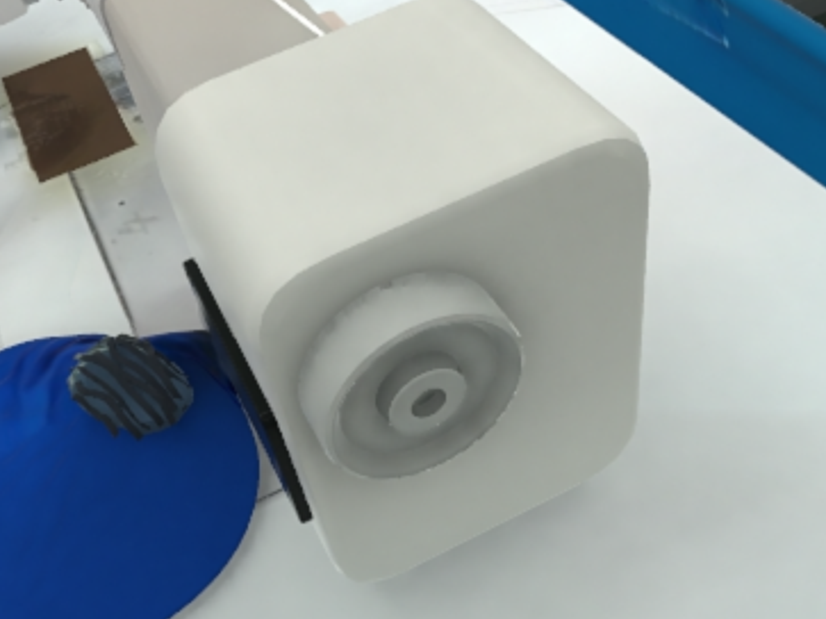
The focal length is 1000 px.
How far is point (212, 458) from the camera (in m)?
0.54
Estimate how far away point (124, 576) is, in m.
0.51
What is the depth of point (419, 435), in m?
0.38
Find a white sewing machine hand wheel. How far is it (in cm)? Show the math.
Pixel: (383, 378)
Endpoints: (316, 437), (502, 313)
Apparent size = √((502 - 316)² + (437 - 313)²) = 224 px
Physical size ≈ 7.8 cm
Depth = focal length × physical size / apparent size = 1000 × 7.8 / 224 = 34.8 cm
